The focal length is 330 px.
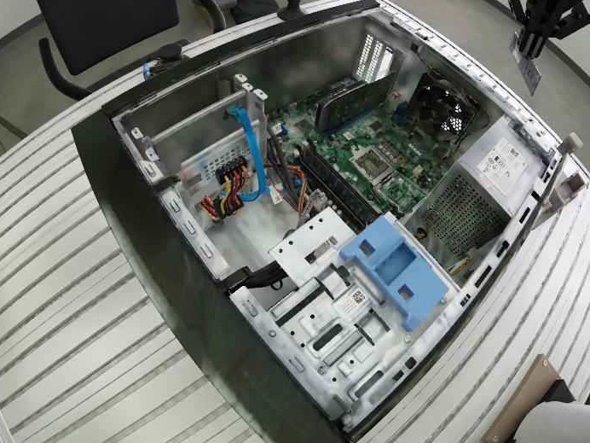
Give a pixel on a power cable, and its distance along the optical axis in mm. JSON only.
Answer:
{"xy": [232, 201], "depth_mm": 261}

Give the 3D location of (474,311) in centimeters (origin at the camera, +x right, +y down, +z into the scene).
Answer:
(13.5, 6.7, 21.4)

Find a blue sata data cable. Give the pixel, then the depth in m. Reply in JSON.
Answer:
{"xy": [238, 113], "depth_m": 0.241}

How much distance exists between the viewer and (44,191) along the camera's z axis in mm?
419

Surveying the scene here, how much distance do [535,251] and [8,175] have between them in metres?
0.927

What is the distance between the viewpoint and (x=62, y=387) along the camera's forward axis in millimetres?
305

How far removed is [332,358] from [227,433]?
20.6cm

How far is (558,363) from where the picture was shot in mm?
368

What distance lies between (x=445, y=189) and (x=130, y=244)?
12.25 inches

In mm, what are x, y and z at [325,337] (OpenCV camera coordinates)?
(21, 82, 220)

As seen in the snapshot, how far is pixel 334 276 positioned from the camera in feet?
0.752

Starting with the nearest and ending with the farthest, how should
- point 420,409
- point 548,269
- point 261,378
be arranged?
point 261,378 → point 420,409 → point 548,269

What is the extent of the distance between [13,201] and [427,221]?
63.9 centimetres

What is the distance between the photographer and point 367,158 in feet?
1.521

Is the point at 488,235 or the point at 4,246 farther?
the point at 4,246

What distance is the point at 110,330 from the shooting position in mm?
347

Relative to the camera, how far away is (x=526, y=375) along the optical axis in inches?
14.02

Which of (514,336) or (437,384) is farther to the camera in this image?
(514,336)

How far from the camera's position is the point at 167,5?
2.938ft

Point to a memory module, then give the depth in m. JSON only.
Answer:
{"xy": [360, 207], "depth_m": 0.399}
